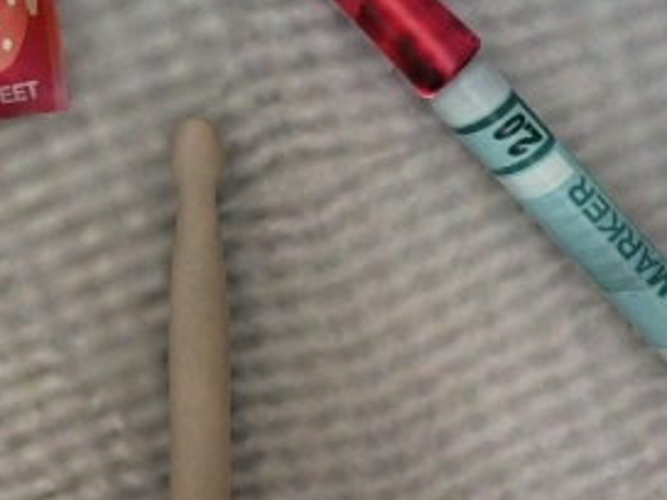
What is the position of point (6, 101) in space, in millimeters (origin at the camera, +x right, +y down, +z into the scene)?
(-81, -37, 236)

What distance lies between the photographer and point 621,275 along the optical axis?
245 mm

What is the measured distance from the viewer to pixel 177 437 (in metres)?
0.24

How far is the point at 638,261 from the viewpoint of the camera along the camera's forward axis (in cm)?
24.4

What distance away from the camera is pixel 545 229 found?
0.818 ft

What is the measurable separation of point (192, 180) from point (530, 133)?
0.266 feet

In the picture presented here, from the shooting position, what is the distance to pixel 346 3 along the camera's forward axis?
23.7 centimetres

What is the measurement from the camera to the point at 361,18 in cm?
23.7

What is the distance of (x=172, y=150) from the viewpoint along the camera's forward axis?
0.24 metres

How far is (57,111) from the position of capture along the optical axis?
0.24m

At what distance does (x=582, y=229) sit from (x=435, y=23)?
0.198 feet

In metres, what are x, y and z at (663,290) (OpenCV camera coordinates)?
(0.079, 0.010, 0.245)
